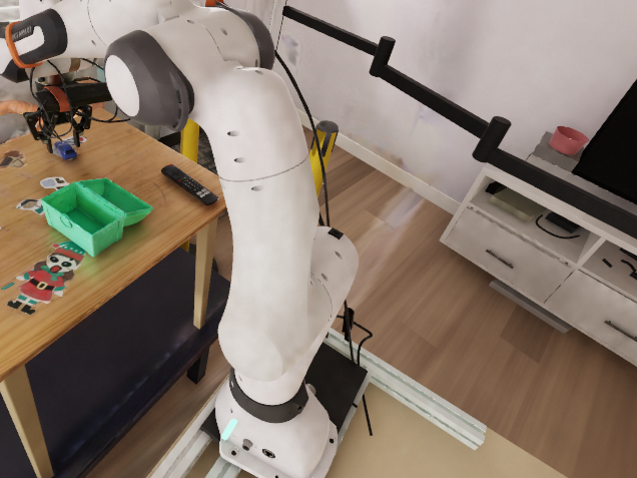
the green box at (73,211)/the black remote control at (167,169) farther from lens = black remote control
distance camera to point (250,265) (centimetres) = 50.7
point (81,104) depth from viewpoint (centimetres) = 78.5
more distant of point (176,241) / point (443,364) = point (443,364)
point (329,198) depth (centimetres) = 266.2
